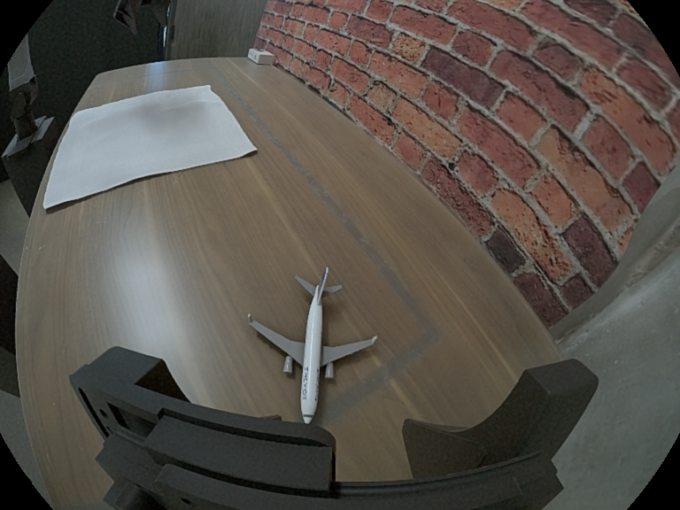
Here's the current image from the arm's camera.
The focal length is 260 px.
Checking: how far is the white handkerchief at pixel x=179, y=125 from my camera right now?
=> around 42.3 cm
Checking: how far is the surface at x=457, y=347 from my camera right now?
=> around 30.7 cm
Checking: how far is the surface at x=166, y=297 from my camera right now?
=> around 23.2 cm
Checking: how far is the surface at x=430, y=119 from my camera right now?
=> around 47.9 cm
